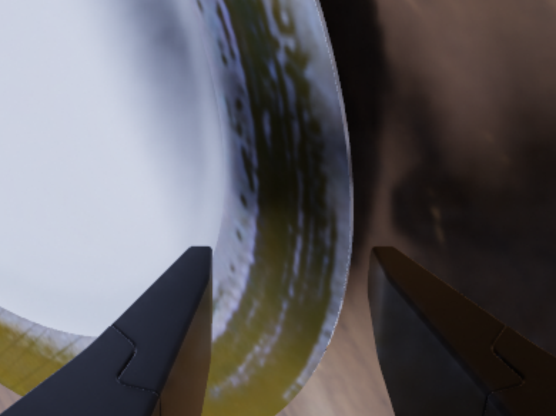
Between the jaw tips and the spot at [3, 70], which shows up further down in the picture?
the jaw tips
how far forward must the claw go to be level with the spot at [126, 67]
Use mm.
43mm
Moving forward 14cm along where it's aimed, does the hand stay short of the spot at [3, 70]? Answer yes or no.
no
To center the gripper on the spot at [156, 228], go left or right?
left
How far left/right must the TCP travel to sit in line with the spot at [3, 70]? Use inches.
left: 2.7in
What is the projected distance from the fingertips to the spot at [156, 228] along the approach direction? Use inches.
1.8in
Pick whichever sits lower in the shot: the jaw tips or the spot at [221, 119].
the jaw tips
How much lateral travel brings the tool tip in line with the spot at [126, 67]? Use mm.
left: 33mm
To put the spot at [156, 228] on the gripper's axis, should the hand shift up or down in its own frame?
down
